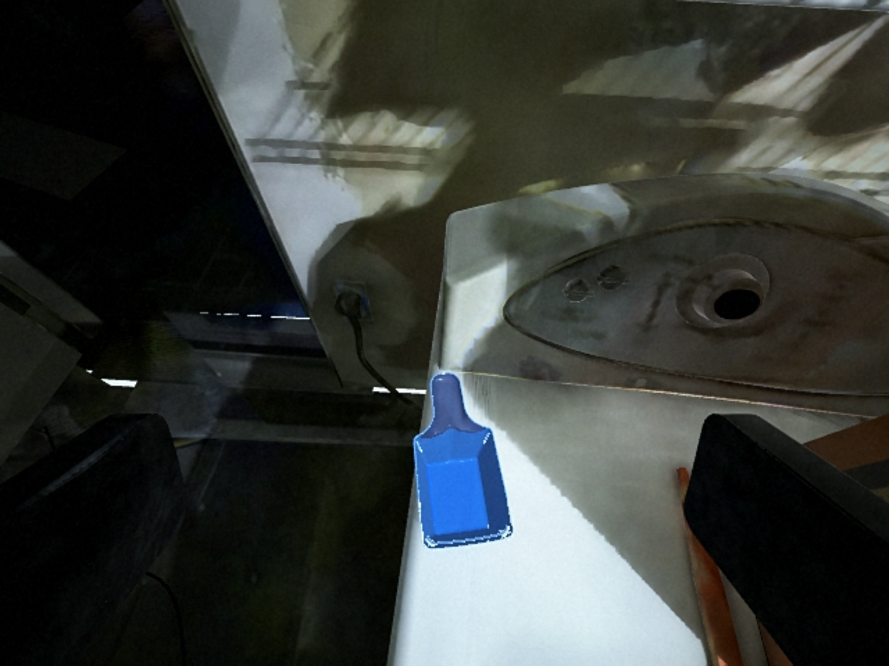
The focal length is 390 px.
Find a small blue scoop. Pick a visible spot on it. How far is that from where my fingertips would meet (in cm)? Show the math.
Where the fingertips would meet: pixel (434, 419), depth ≈ 7.7 cm
Small blue scoop: pixel (468, 519), depth ≈ 29.7 cm
Ahead = object depth - fingertip depth = 29.7 - 7.7 = 22.0 cm
Right of the fingertips ≈ 2.1 cm
Down from the fingertips ≈ 12.7 cm
Total distance = √(ahead² + right² + down²) = √(22.0² + 2.1² + 12.7²) = 25.5 cm
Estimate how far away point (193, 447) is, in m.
1.241
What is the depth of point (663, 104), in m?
0.488
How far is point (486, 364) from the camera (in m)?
0.358
